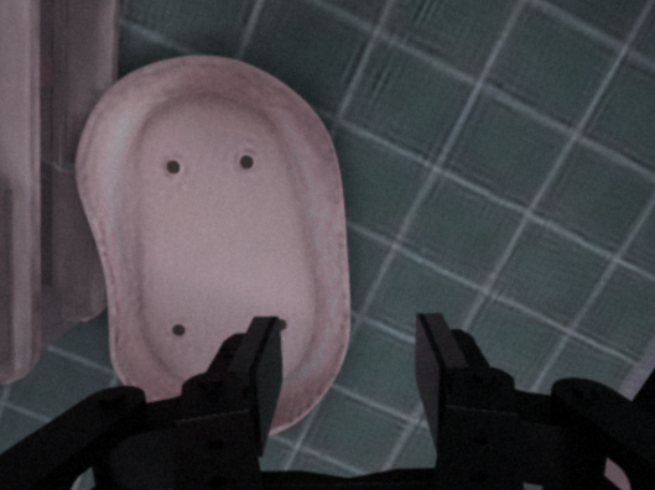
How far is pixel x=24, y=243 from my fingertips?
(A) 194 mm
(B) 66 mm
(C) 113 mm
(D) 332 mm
C
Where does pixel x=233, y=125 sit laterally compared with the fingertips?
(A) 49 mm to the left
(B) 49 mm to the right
A
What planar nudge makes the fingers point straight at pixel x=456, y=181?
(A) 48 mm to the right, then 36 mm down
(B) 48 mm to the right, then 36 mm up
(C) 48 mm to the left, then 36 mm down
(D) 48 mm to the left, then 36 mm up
B
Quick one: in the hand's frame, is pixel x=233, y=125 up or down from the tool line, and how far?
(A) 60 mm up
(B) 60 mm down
A
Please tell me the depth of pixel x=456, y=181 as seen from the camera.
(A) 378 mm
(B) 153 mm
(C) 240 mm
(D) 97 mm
C
